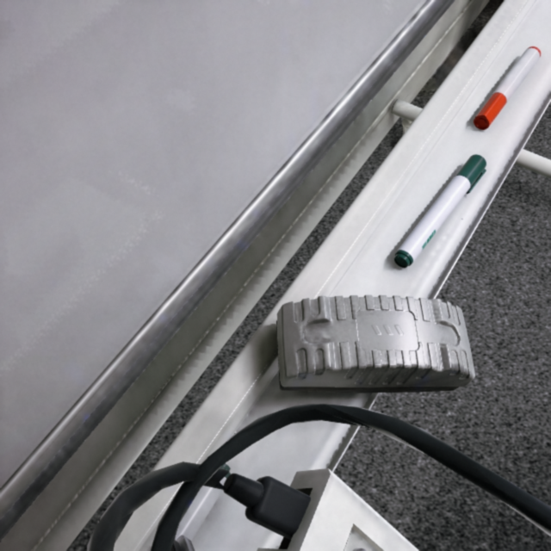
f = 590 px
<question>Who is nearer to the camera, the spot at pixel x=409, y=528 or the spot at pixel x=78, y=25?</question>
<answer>The spot at pixel x=78, y=25</answer>
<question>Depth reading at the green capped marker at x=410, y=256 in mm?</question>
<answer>497mm</answer>
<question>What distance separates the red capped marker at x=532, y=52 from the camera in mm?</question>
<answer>639mm</answer>
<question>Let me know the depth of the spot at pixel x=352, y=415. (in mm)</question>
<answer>164mm</answer>
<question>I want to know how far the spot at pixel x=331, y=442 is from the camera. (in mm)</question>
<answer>426mm</answer>
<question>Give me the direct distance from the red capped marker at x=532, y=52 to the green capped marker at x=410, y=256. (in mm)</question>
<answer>311mm</answer>
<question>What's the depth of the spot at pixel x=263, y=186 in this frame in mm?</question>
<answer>250mm</answer>
